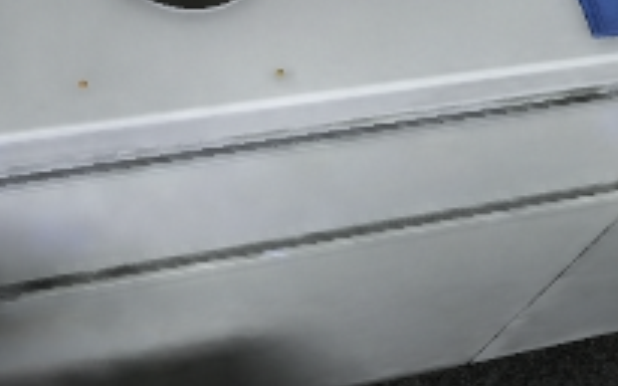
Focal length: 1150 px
### Tell me how far into the scene the surface at (408, 64) sits, measured from the camera. I need it in mm.
About 636 mm from the camera.

### Is the surface at (327, 372) in excess of 2500 mm from the lens?
No.

### Give the depth of the surface at (161, 158) relative to the camera. I need it in mm.
Somewhere near 676 mm.

### Would you say the surface at (185, 224) is behind the surface at (610, 378), depth-wise, from the camera's view?
No.

### Tell me the distance from the viewpoint to the surface at (574, 236). I need it in mm.
It's 991 mm away.

